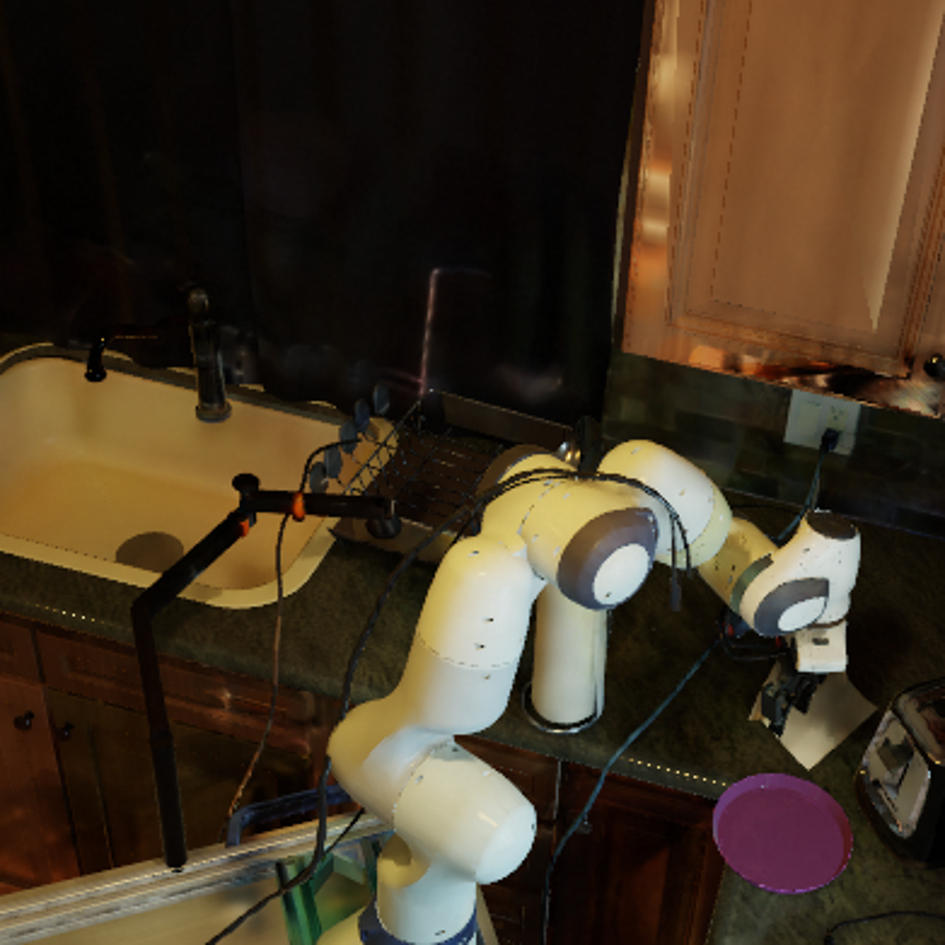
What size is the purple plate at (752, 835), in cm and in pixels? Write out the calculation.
Real span ≈ 18.5 cm
Opposite edges: (713, 833), (853, 833)
Span in the image = 853 − 713 = 140 px
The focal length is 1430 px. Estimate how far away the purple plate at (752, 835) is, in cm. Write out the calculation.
Depth = focal length × real span / span in the image = 1430 × 18.5 / 140 = 189.0 cm
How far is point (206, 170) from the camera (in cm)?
232.7
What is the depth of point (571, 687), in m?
1.961
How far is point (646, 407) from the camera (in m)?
2.429
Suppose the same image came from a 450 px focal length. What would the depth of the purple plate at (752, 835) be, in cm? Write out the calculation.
Depth = focal length × real span / span in the image = 450 × 18.5 / 140 = 59.5 cm
